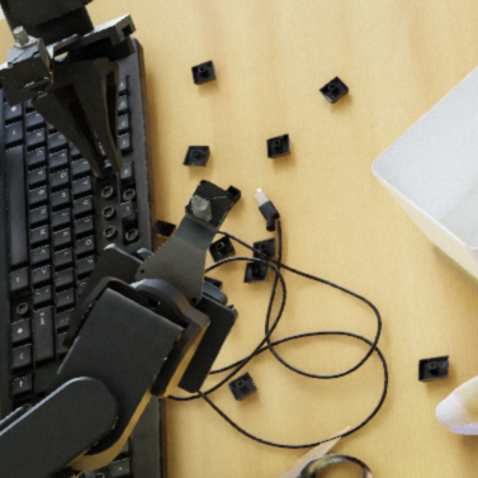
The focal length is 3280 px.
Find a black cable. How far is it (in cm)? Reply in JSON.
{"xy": [266, 336], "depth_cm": 239.5}
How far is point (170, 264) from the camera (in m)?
2.225
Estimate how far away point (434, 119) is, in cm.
233.9
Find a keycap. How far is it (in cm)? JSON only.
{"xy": [438, 368], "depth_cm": 232.7}
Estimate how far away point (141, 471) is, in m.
2.363
